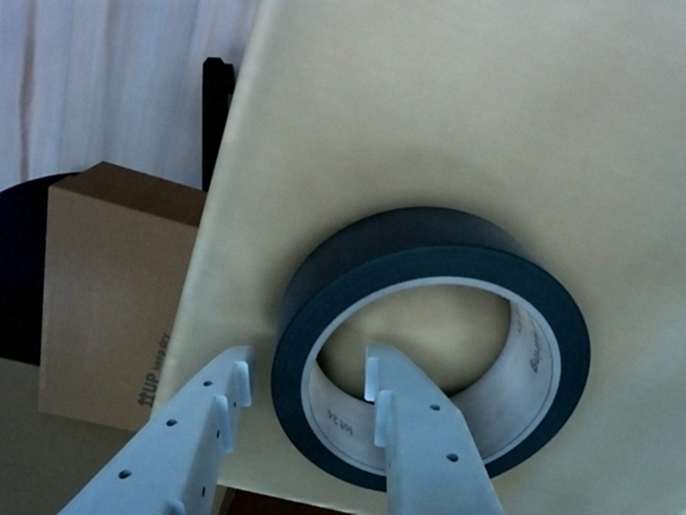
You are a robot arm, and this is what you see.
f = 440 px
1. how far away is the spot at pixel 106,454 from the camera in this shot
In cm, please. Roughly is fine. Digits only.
45
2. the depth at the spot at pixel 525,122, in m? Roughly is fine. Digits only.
0.08
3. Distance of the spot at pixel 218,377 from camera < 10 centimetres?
yep
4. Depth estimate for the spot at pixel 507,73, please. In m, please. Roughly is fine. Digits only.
0.08
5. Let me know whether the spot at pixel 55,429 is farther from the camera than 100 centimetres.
nope
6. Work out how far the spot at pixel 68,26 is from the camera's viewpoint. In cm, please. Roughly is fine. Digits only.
73
